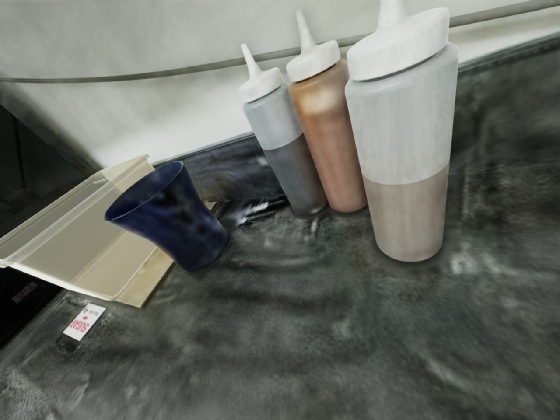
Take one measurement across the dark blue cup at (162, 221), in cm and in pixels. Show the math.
Real size ≈ 13.2 cm
Edge pixels: (137, 181), (193, 271)
Size in the image = √((193 − 137)² + (271 − 181)²) = 106 px
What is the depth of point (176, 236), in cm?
23.0
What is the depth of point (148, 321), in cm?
23.8
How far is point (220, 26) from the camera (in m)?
0.204
